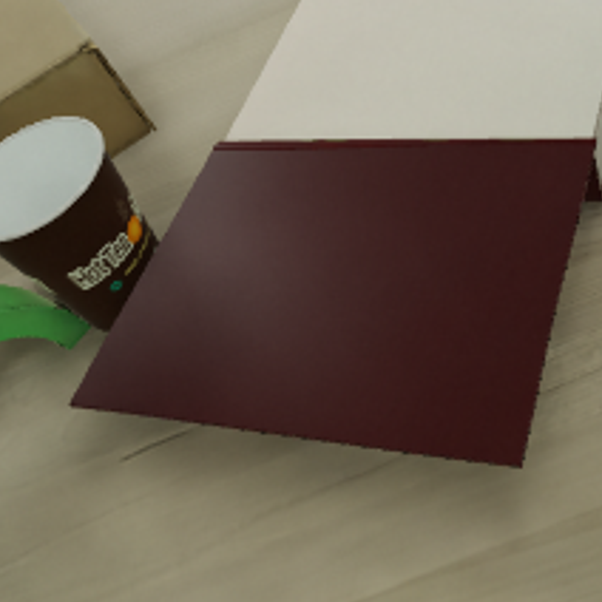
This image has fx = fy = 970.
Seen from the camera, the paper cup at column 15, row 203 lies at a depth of fifty-nine centimetres.
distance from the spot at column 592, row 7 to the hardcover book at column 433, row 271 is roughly twenty-one centimetres
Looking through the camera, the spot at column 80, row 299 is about fifty-seven centimetres away.
